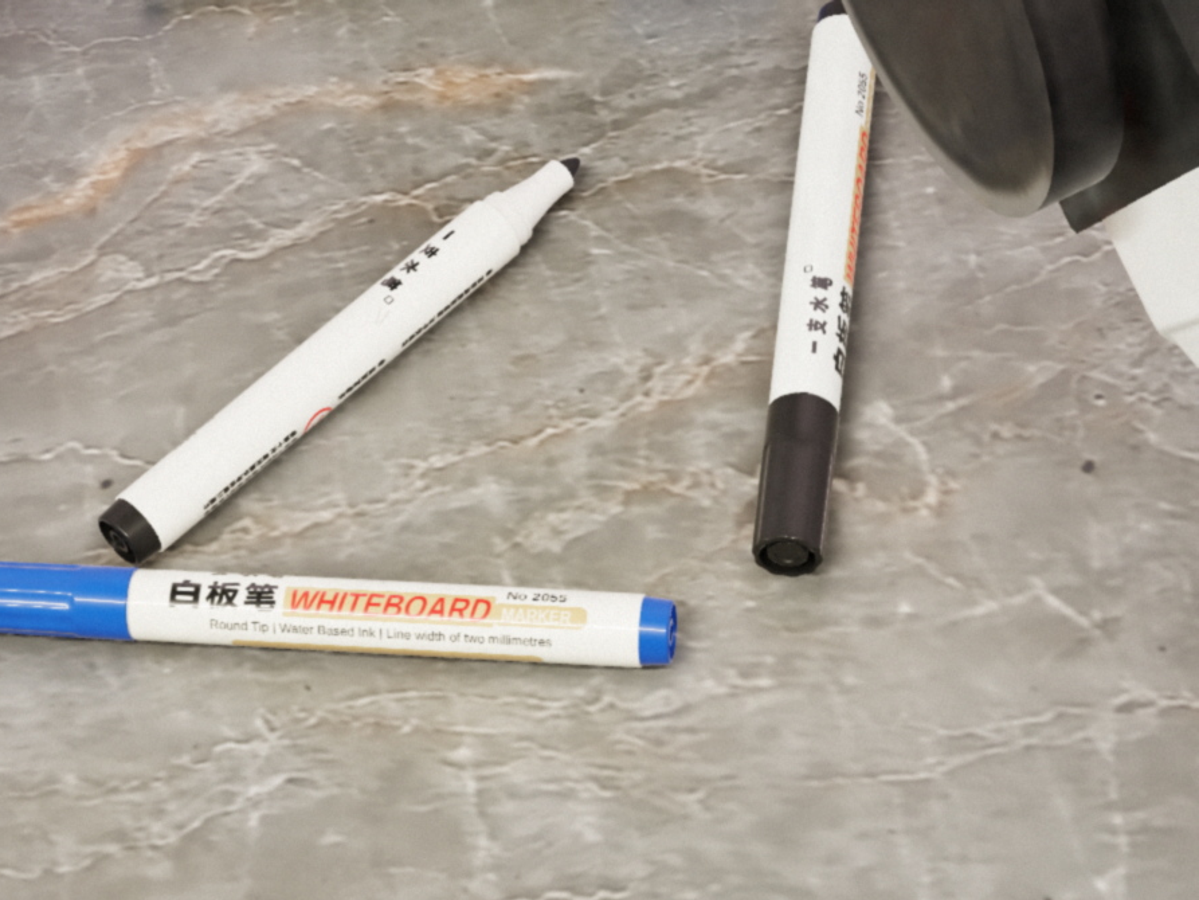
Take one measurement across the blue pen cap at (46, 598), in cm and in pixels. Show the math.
True size ≈ 1.4 cm
Opposite edges: (44, 635), (48, 563)
Size in the image = √((48 - 44)² + (635 - 563)²) = 72 px
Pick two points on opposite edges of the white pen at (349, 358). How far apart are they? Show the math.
True size ≈ 1.4 cm
Opposite edges: (323, 326), (367, 380)
Size in the image = √((367 - 323)² + (380 - 326)²) = 70 px
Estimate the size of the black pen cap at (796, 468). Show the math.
True size ≈ 3.6 cm
Opposite edges: (785, 576), (805, 393)
Size in the image = √((805 - 785)² + (576 - 393)²) = 184 px
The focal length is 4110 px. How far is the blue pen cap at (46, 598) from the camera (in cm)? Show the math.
Distance = focal length × true size / size in the image = 4110 × 1.4 / 72 = 79.9 cm
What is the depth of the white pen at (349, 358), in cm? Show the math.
Distance = focal length × true size / size in the image = 4110 × 1.4 / 70 = 82.2 cm
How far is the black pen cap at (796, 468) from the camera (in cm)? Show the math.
Distance = focal length × true size / size in the image = 4110 × 3.6 / 184 = 80.4 cm
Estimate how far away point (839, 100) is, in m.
0.833
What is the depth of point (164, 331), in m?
0.835
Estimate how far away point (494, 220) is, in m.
0.825
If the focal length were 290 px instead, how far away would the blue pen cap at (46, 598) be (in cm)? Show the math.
Distance = focal length × true size / size in the image = 290 × 1.4 / 72 = 5.6 cm
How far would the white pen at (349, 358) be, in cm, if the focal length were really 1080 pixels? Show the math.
Distance = focal length × true size / size in the image = 1080 × 1.4 / 70 = 21.6 cm
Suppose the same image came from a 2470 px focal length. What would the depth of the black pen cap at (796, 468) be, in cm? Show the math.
Distance = focal length × true size / size in the image = 2470 × 3.6 / 184 = 48.3 cm
